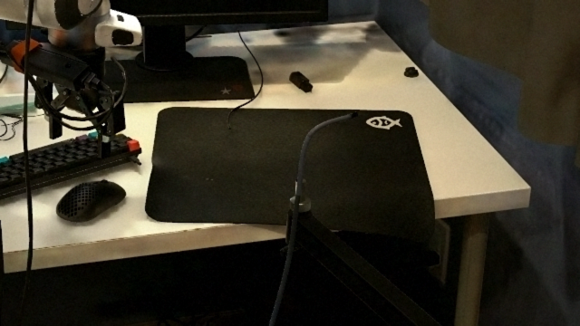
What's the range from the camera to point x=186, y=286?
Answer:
About 294 centimeters from the camera.
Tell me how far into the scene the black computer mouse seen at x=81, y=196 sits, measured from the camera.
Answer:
It's 197 centimeters away.
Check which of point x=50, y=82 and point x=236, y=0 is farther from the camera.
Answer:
Point x=236, y=0 is the more distant one.
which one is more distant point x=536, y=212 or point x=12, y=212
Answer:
point x=536, y=212
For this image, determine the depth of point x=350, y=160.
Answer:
Maybe 217 centimeters.
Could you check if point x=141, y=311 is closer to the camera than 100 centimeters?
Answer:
no
